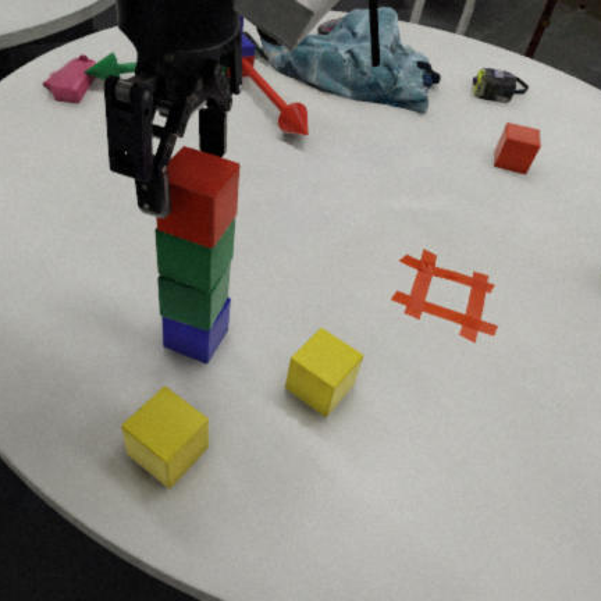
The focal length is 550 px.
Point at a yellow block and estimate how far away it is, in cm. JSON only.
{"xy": [167, 443], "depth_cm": 42.6}
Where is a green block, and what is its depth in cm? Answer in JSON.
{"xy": [203, 317], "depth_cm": 48.9}
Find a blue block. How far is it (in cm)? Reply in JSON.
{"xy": [178, 333], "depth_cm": 52.0}
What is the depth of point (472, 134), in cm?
90.1
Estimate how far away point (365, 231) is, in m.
0.70
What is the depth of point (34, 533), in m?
1.11
